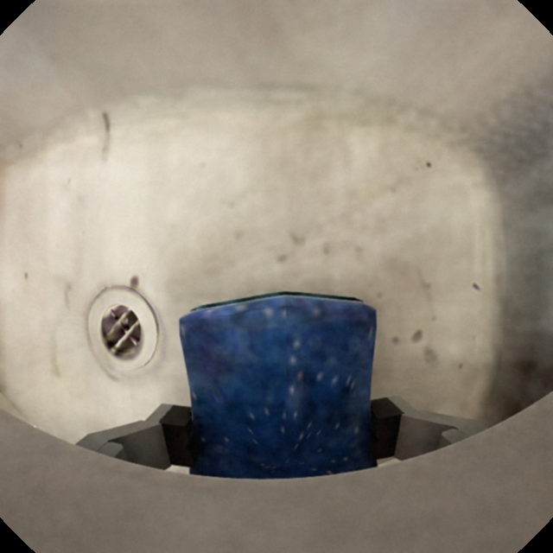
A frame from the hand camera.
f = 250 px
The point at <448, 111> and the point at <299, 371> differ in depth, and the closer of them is the point at <299, 371>.
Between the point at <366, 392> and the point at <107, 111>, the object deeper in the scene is the point at <107, 111>.
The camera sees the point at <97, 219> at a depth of 12.3 cm.
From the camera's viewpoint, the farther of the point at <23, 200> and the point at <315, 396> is the point at <23, 200>.
